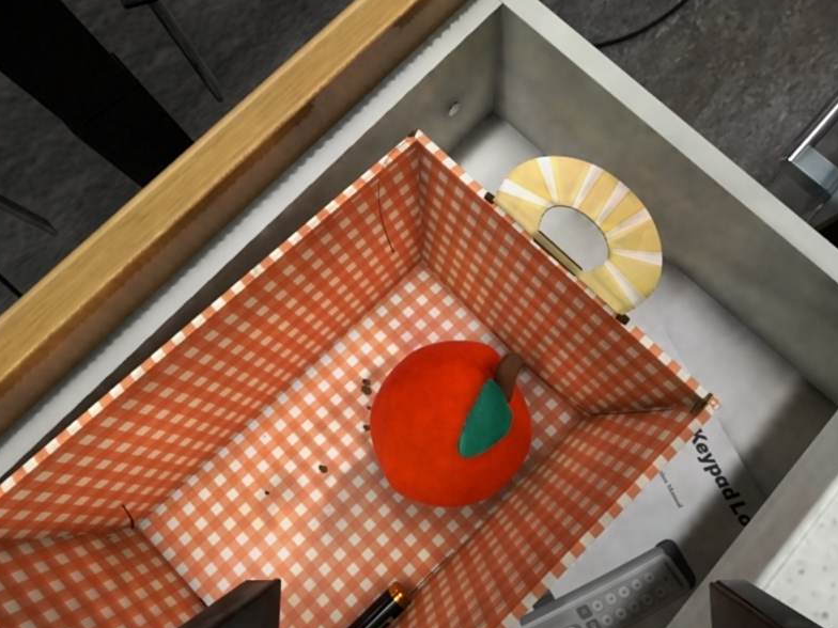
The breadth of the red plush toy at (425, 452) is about 8 centimeters.
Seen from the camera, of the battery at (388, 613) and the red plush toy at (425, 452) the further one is the battery.
